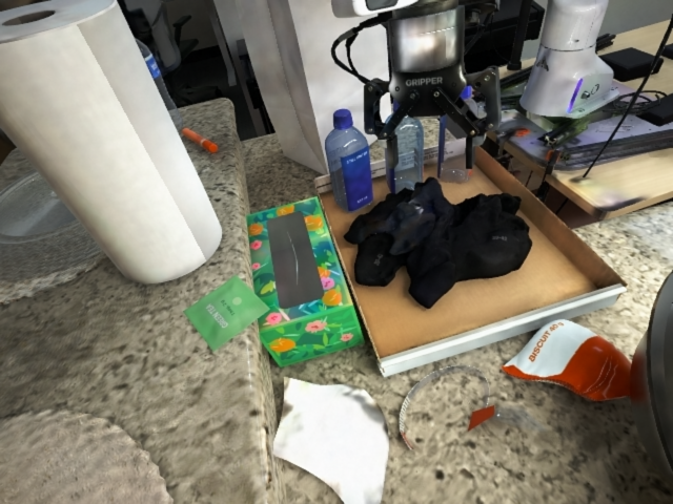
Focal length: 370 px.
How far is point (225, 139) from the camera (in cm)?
72.5
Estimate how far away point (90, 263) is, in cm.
51.7
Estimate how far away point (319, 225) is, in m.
0.54
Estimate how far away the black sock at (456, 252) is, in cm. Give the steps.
Physical size ≈ 16.4 cm
Endpoints: (409, 274), (510, 229)
Size in the image = sqrt((510 - 409)^2 + (274 - 229)^2) = 111 px
Distance = focal length * physical size / size in the image = 370 * 16.4 / 111 = 54.7 cm
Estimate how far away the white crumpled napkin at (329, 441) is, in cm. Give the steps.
Physical size ≈ 12.5 cm
Endpoints: (276, 433), (389, 450)
Size in the image = sqrt((389 - 276)^2 + (450 - 433)^2) = 114 px
Distance = focal length * physical size / size in the image = 370 * 12.5 / 114 = 40.6 cm
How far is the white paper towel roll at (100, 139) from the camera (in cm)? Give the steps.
Physical size ≈ 13.6 cm
Endpoints: (35, 169), (166, 109)
Size in the image = sqrt((166 - 35)^2 + (169 - 109)^2) = 144 px
Distance = focal length * physical size / size in the image = 370 * 13.6 / 144 = 34.9 cm
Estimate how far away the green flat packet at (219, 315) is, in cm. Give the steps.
Physical size ≈ 7.4 cm
Endpoints: (198, 331), (252, 291)
Size in the image = sqrt((252 - 198)^2 + (331 - 291)^2) = 67 px
Distance = focal length * physical size / size in the image = 370 * 7.4 / 67 = 40.9 cm
